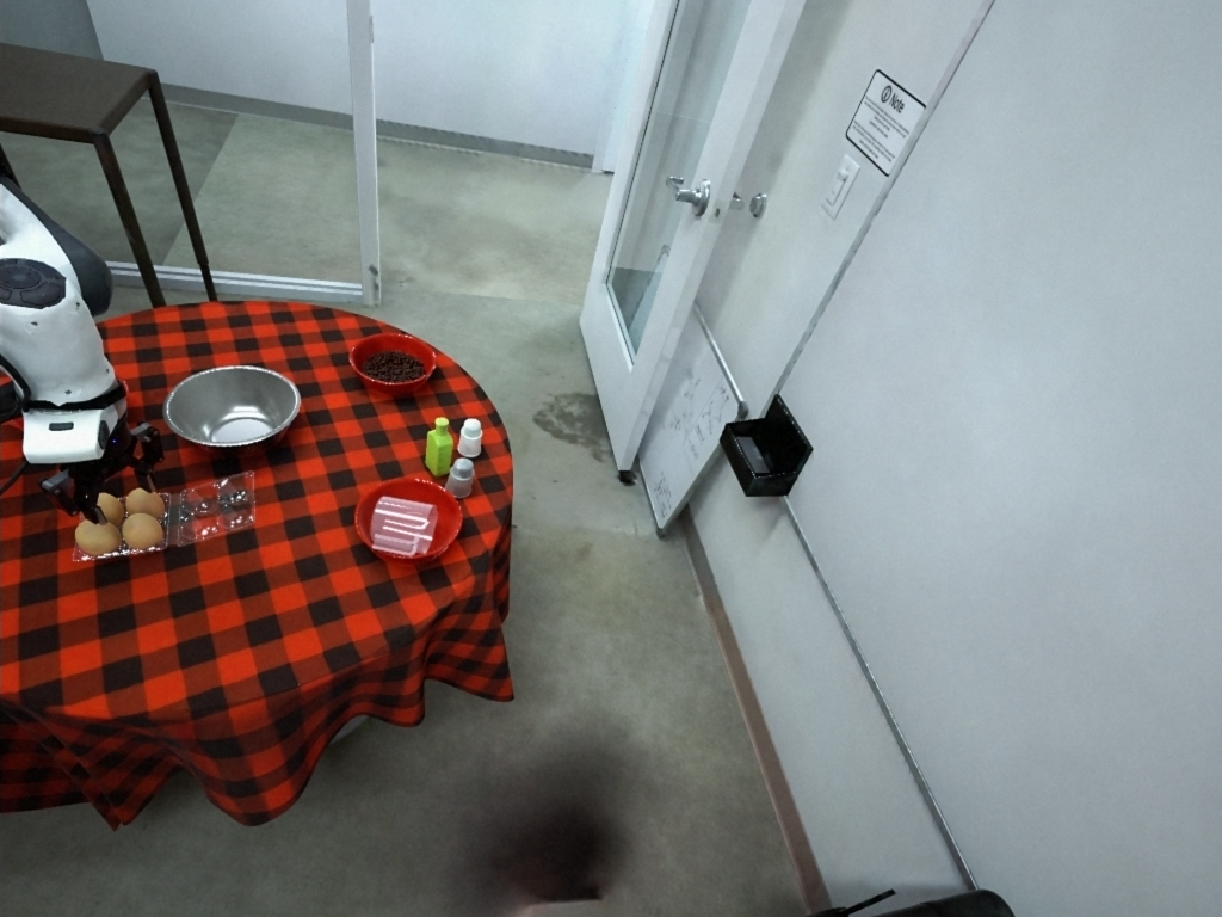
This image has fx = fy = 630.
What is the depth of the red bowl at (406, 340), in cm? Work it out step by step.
Actual size ≈ 15.9 cm
Edges: (350, 364), (435, 364)
Apparent size = 435 - 350 = 85 px
Distance from the camera = focal length * actual size / apparent size = 630 * 15.9 / 85 = 117.8 cm
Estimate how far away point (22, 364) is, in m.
0.627
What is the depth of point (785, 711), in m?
1.569
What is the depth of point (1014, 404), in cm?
96.7
